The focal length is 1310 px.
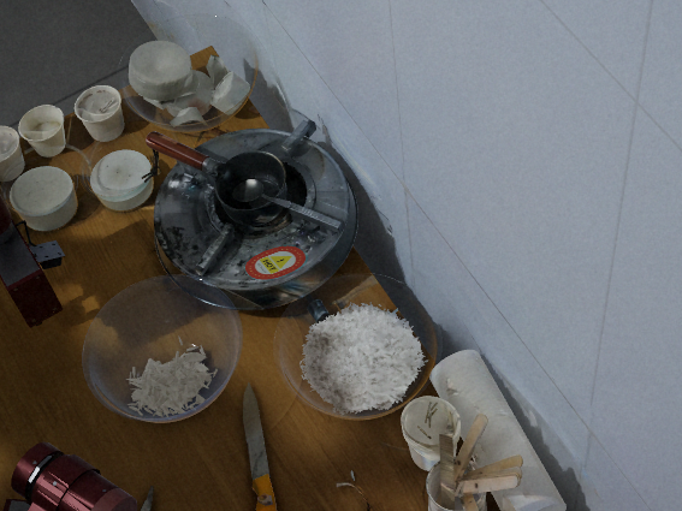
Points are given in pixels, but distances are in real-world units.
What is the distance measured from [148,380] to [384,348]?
0.930 ft

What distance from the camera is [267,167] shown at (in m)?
1.643

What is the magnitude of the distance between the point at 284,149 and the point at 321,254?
0.155 metres

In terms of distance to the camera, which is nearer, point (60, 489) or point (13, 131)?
point (60, 489)

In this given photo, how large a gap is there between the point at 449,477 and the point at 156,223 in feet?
1.609

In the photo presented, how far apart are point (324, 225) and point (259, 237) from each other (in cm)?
8.2

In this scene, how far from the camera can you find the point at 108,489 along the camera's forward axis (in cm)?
112.4

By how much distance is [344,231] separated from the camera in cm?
160.2

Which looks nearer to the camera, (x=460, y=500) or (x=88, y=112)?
(x=460, y=500)

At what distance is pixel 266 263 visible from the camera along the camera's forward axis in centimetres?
158.0

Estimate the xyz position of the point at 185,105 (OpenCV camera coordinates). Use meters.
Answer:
(-0.212, -0.205, 1.789)

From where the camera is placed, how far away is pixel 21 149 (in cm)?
177.1

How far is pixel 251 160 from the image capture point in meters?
1.637

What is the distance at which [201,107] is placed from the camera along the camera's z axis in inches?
70.39

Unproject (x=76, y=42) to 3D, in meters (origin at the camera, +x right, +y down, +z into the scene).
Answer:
(-0.520, -0.418, 2.577)

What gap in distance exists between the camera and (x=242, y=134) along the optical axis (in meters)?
1.693

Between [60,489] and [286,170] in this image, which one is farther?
[286,170]
